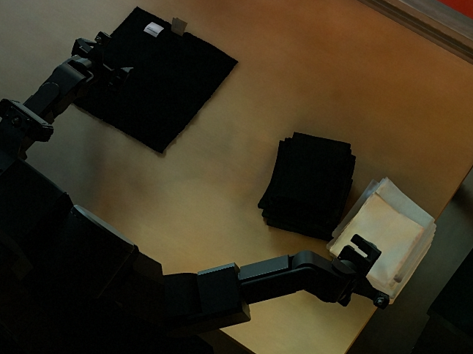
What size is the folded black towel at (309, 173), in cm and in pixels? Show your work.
True size ≈ 16.8 cm
Edges: (299, 205), (322, 137)
Apparent size = √((322 − 299)² + (205 − 137)²) = 72 px
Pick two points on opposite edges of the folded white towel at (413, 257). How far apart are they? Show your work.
True size ≈ 15.5 cm
Edges: (396, 281), (436, 226)
Apparent size = √((436 − 396)² + (281 − 226)²) = 68 px
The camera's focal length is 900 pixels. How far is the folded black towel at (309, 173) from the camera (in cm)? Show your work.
Depth = focal length × true size / apparent size = 900 × 16.8 / 72 = 210.0 cm
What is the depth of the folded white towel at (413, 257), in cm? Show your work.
Depth = focal length × true size / apparent size = 900 × 15.5 / 68 = 205.1 cm
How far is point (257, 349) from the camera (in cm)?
193.0
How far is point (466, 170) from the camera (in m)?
2.12
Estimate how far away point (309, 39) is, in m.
2.27
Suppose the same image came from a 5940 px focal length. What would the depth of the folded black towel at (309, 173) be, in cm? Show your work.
Depth = focal length × true size / apparent size = 5940 × 16.8 / 72 = 1386.0 cm
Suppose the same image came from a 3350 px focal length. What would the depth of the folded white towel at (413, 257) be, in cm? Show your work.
Depth = focal length × true size / apparent size = 3350 × 15.5 / 68 = 763.6 cm
